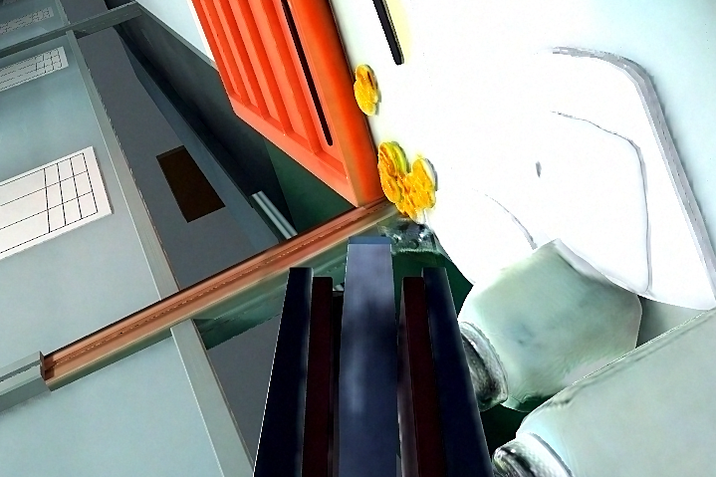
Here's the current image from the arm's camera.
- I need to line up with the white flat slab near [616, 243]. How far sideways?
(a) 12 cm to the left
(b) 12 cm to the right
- (b)
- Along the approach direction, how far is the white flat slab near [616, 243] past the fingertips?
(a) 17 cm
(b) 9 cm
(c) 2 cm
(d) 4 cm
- (a)
